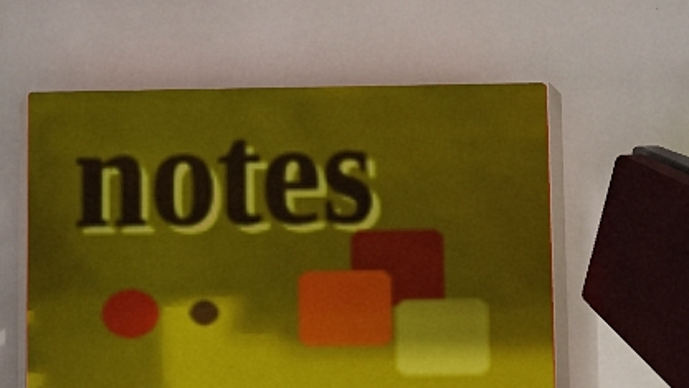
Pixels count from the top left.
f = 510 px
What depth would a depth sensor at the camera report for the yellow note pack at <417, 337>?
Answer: 7.7 cm
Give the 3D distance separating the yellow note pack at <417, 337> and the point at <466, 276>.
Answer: 1.2 cm
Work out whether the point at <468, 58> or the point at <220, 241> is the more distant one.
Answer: The point at <468, 58>
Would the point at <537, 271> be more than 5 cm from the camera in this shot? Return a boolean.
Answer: True
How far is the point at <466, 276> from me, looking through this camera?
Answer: 7.8 cm
